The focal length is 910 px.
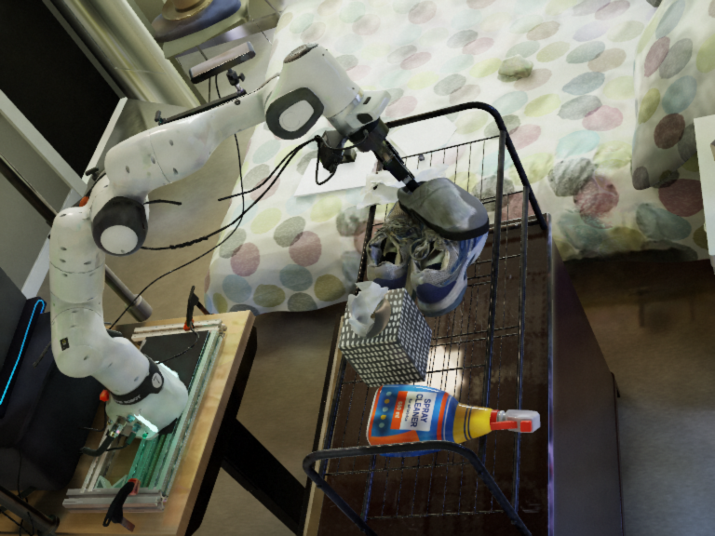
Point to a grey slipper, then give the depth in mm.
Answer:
(449,221), 1647 mm

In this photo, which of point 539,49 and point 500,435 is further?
point 539,49

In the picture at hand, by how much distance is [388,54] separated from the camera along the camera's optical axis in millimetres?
3614

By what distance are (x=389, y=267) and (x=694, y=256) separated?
135.0 centimetres

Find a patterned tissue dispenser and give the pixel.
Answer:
[379,326]

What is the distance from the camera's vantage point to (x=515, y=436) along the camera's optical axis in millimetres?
1646

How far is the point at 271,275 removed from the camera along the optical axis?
3.19 meters

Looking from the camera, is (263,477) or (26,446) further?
(263,477)

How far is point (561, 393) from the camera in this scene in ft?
6.50

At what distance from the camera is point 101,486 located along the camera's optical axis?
2.14 m

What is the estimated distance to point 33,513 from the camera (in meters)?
2.10

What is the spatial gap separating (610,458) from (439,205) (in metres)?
1.04

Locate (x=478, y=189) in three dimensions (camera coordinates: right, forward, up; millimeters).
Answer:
(378, 2868, 247)

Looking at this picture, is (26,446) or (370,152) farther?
(370,152)

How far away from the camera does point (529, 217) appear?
86.14 inches

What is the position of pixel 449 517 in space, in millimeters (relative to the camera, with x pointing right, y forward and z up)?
(177, 1768, -484)

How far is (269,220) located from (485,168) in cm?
82.0

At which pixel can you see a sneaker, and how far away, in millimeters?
(432, 261), 1683 millimeters

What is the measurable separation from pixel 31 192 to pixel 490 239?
3.701 feet

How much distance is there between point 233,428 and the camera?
226.3 centimetres
